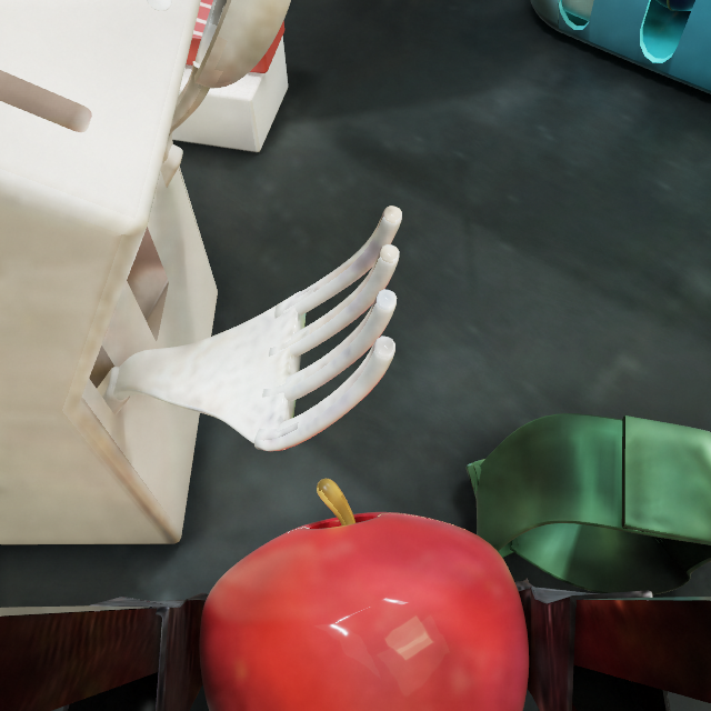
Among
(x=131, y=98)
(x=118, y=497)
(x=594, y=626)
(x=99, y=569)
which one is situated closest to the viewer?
(x=131, y=98)

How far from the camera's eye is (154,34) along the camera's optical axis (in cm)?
7.4

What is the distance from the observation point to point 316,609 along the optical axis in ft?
0.29

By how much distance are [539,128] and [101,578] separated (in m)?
0.20

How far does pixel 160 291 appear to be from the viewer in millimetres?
139

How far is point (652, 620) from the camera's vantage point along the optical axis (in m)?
0.08

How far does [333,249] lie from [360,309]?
0.12m

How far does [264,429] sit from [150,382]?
0.90 inches

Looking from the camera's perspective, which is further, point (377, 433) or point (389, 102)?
point (389, 102)

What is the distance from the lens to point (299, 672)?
0.09 meters

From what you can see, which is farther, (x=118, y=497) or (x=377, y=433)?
(x=377, y=433)

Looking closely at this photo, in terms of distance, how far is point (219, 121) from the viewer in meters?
0.21

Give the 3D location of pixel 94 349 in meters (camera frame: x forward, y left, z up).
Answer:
(0.079, 0.032, 0.001)

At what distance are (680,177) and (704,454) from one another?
0.13 m

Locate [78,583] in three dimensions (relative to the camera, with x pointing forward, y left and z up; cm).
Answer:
(14.4, 6.2, -5.1)

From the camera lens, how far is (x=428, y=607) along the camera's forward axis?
0.09m

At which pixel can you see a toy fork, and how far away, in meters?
[219, 380], 0.090 meters

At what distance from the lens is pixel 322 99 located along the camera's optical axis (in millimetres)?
234
